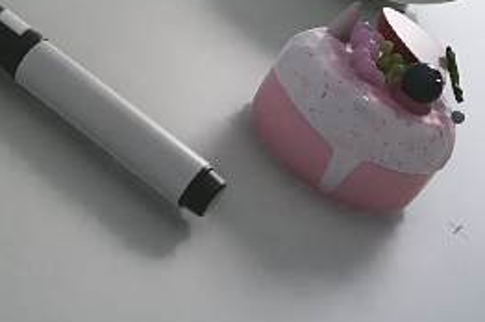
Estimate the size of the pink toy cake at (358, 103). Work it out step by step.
Actual size ≈ 6.6 cm
Edge pixels: (280, 50), (446, 162)
Apparent size = √((446 - 280)² + (162 - 50)²) = 200 px
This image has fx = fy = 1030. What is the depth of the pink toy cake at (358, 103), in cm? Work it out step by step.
Distance from the camera = focal length × actual size / apparent size = 1030 × 6.6 / 200 = 34.0 cm
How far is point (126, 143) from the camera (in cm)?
29.8
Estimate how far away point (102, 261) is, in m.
0.270
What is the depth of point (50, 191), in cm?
28.4
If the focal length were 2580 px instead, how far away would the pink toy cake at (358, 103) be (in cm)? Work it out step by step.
Distance from the camera = focal length × actual size / apparent size = 2580 × 6.6 / 200 = 85.1 cm
